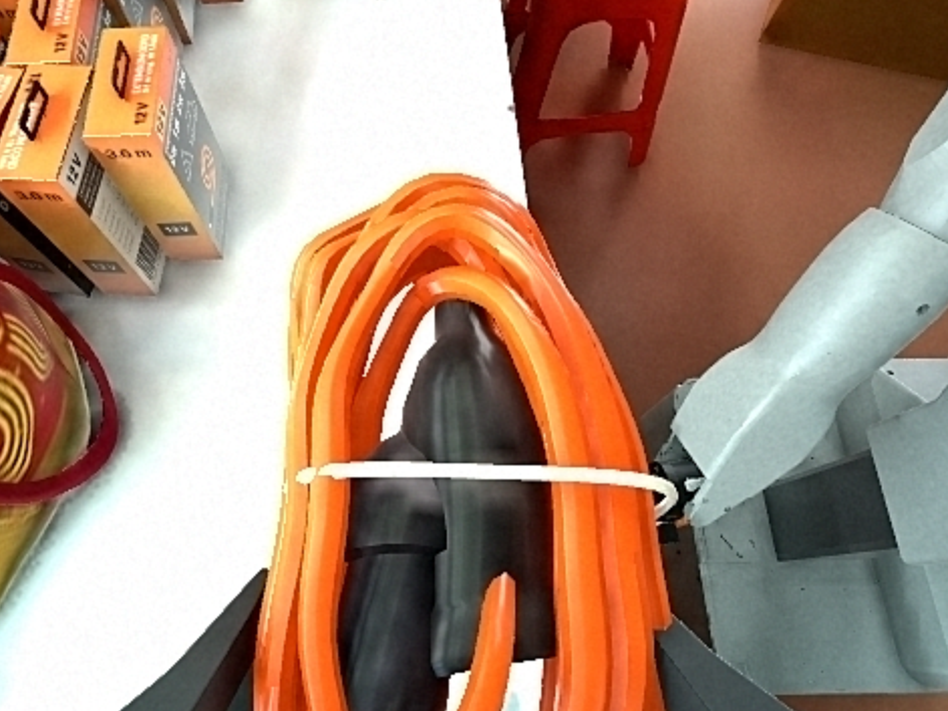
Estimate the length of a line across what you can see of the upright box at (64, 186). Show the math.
Physical size ≈ 18.6 cm
Opposite edges: (22, 76), (106, 294)
Apparent size = √((106 - 22)² + (294 - 76)²) = 234 px
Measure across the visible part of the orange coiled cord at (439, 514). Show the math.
Physical size ≈ 6.4 cm
Opposite edges: (279, 509), (656, 522)
Apparent size = √((656 - 279)² + (522 - 509)²) = 377 px
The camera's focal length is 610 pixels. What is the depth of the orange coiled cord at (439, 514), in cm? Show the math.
Distance = focal length × physical size / apparent size = 610 × 6.4 / 377 = 10.4 cm
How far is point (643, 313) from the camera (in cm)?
140.1
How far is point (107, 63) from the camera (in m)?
0.458
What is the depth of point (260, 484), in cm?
51.5
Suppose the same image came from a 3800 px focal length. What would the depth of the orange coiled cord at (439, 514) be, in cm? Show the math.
Distance = focal length × physical size / apparent size = 3800 × 6.4 / 377 = 64.5 cm
